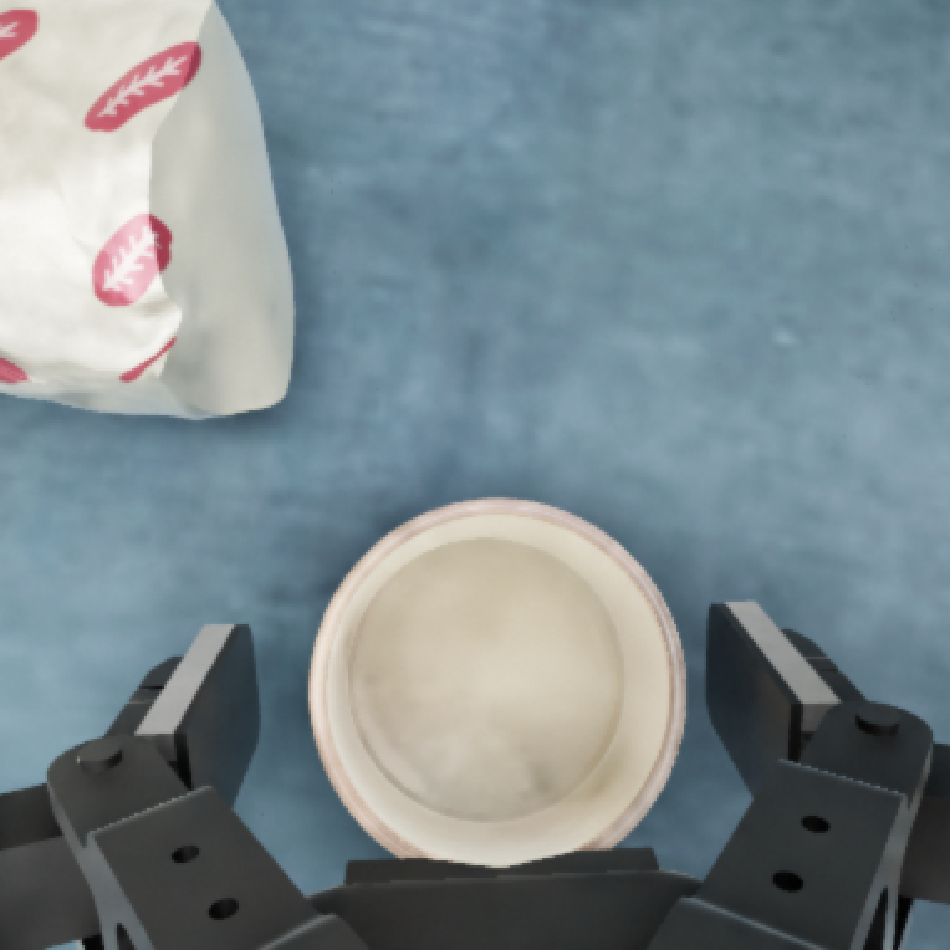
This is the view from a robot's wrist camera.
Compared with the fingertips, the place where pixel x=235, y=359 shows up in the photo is higher.
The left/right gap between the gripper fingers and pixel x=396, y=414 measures 1.6 centimeters left.
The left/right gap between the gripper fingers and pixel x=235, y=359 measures 4.2 centimeters left.
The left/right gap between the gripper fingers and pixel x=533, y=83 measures 1.3 centimeters right.
